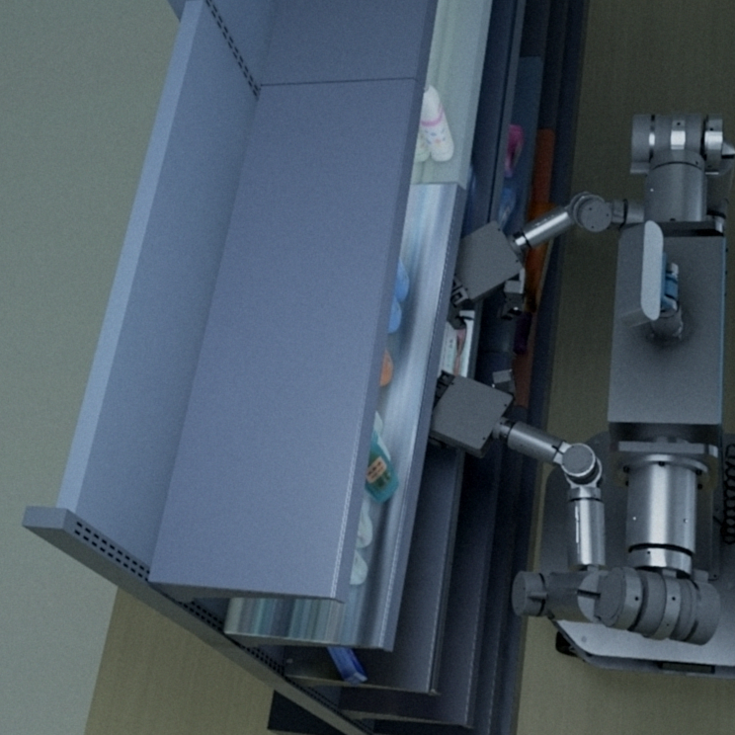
Query: From the camera, how far is pixel (694, 280)? Roughly is fine. Write numbers in words.
Result: One hundred ninety centimetres.
Query: Which is more close to camera, pixel (670, 138) or pixel (701, 615)?
Result: Pixel (701, 615).
Query: Say the depth of pixel (698, 514). Roughly is fine. Write numbers in words.
Result: Two hundred forty-two centimetres.
